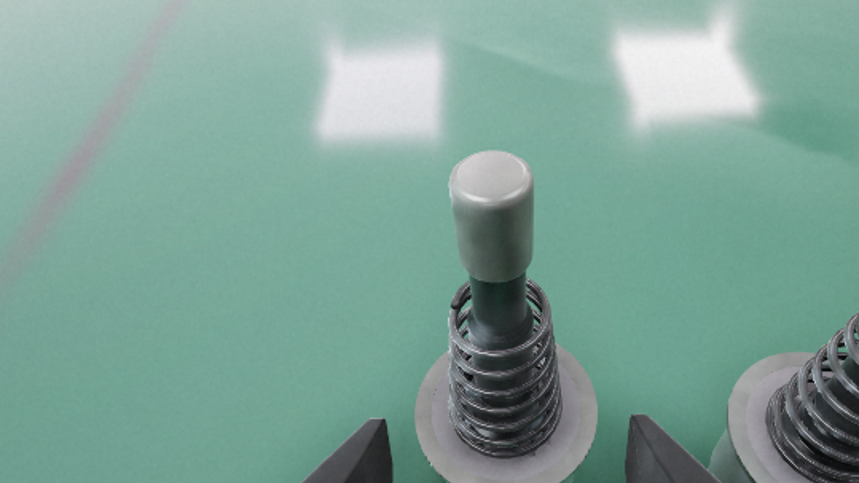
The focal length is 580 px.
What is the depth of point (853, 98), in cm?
20.7
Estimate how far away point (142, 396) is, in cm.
13.9
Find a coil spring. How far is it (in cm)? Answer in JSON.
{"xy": [555, 400], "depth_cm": 9.2}
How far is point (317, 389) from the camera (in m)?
0.138
